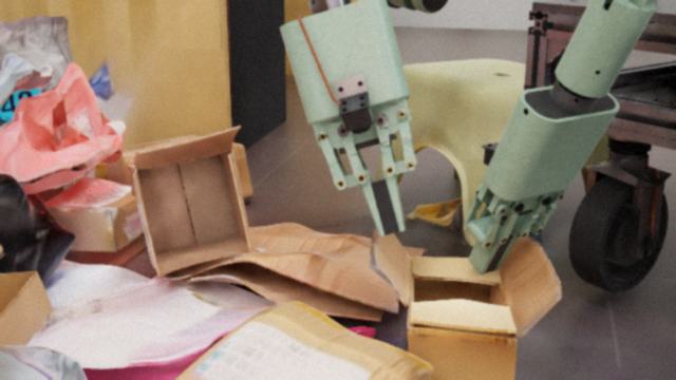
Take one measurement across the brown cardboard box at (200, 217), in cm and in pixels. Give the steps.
Real size ≈ 14.9 cm
Edges: (181, 142), (211, 259)
Apparent size = √((211 - 181)² + (259 - 142)²) = 121 px
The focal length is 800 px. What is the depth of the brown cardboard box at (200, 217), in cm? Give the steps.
Depth = focal length · real size / apparent size = 800 · 14.9 / 121 = 98.5 cm
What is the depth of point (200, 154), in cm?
101.6
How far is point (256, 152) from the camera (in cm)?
169.5
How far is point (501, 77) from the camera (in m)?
1.277
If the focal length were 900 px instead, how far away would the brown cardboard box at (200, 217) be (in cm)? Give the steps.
Depth = focal length · real size / apparent size = 900 · 14.9 / 121 = 110.8 cm
